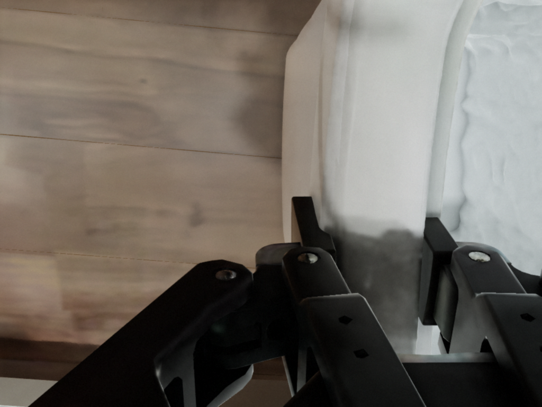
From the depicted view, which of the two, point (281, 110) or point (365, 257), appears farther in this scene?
point (281, 110)

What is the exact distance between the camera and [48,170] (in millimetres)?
717

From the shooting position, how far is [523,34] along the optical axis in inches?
20.46

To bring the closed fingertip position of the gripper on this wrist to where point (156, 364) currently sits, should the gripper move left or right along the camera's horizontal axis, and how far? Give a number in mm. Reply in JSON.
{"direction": "left", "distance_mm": 46}

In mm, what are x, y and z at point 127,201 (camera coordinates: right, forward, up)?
(-185, 730, 3)

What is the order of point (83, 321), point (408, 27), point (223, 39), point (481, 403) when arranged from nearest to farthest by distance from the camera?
point (481, 403) → point (408, 27) → point (223, 39) → point (83, 321)

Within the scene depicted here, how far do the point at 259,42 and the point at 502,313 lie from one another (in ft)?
2.07

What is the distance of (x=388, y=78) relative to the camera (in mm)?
134

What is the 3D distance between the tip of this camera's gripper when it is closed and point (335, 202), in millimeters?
34

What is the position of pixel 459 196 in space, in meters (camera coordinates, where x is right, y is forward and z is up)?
(0.242, 0.727, 0.009)

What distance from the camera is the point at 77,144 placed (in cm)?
71.1

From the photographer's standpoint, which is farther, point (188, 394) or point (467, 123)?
point (467, 123)

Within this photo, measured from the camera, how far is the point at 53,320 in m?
0.76

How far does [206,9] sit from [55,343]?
0.48 meters

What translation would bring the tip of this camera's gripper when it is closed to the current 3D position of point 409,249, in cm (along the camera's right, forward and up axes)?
(0.8, -3.4, -0.4)

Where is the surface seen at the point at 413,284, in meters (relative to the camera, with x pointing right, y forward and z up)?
(0.036, 0.143, -0.021)

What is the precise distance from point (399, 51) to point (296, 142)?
293 mm

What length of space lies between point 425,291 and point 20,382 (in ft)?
2.09

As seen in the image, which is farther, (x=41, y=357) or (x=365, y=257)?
(x=41, y=357)

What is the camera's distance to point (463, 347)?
12.0 centimetres

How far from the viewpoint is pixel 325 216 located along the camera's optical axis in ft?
0.48

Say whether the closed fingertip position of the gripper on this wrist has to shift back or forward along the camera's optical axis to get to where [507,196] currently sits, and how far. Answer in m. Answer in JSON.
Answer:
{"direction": "forward", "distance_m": 0.441}

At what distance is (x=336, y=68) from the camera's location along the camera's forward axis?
0.456 ft

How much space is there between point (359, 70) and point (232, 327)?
0.07 m

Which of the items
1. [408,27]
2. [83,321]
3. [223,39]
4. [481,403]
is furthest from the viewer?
[83,321]

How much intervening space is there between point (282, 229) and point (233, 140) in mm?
133

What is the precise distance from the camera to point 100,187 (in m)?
0.72
